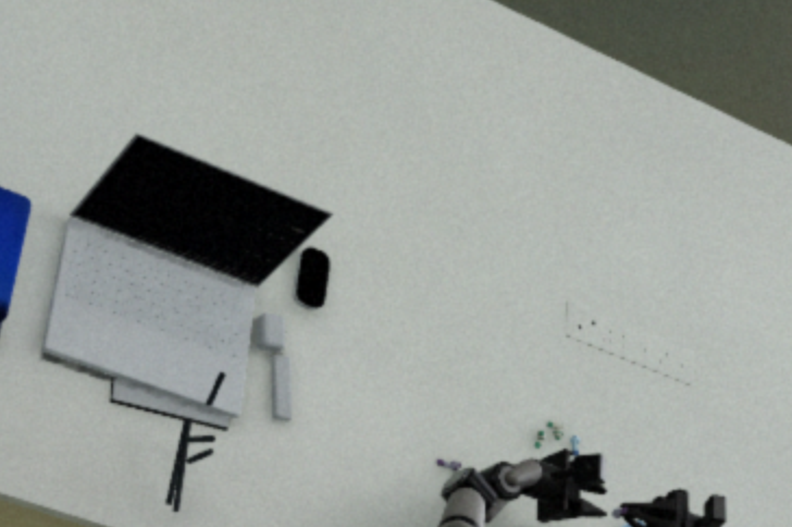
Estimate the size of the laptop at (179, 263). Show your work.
Physical span ≈ 33.0 cm
Edges: (131, 383), (219, 167)
Apparent span = sqrt((219 - 131)^2 + (383 - 167)^2) = 233 px
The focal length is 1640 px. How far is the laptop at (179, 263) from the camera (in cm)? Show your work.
Distance = focal length * physical span / apparent span = 1640 * 33.0 / 233 = 232.3 cm
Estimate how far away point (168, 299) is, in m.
2.404
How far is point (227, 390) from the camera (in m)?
2.392
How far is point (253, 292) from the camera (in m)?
2.482
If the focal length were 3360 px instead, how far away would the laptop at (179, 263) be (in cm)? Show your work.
Distance = focal length * physical span / apparent span = 3360 * 33.0 / 233 = 475.9 cm
